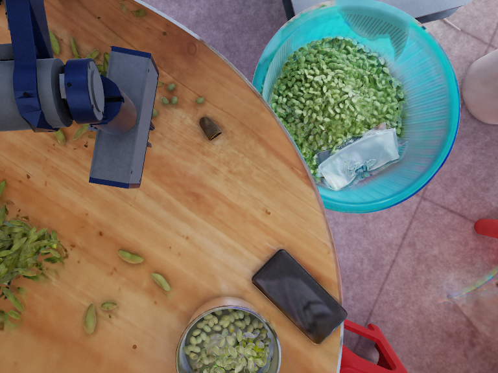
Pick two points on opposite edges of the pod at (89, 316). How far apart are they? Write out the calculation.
True size ≈ 4.6 cm
Edge pixels: (89, 304), (89, 333)
Apparent size = 333 − 304 = 29 px
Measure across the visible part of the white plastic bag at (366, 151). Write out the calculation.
True size ≈ 17.9 cm
Edge pixels: (322, 174), (396, 137)
Apparent size = √((396 − 322)² + (174 − 137)²) = 83 px
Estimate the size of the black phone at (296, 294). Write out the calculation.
True size ≈ 16.2 cm
Edge pixels: (265, 263), (333, 331)
Apparent size = √((333 − 265)² + (331 − 263)²) = 96 px
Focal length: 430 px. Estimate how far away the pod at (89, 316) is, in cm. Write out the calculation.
Depth = focal length × true size ÷ apparent size = 430 × 4.6 ÷ 29 = 68.2 cm
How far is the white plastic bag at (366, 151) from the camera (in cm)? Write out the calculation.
Depth = focal length × true size ÷ apparent size = 430 × 17.9 ÷ 83 = 92.7 cm
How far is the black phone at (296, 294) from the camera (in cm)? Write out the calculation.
Depth = focal length × true size ÷ apparent size = 430 × 16.2 ÷ 96 = 72.6 cm
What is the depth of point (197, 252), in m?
0.690
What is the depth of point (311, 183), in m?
0.706
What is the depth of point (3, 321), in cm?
66.4
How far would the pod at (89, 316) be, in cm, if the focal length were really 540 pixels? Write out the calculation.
Depth = focal length × true size ÷ apparent size = 540 × 4.6 ÷ 29 = 85.7 cm
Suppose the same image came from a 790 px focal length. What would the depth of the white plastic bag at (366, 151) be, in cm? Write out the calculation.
Depth = focal length × true size ÷ apparent size = 790 × 17.9 ÷ 83 = 170.4 cm
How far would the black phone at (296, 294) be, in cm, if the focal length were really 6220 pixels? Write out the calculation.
Depth = focal length × true size ÷ apparent size = 6220 × 16.2 ÷ 96 = 1049.6 cm
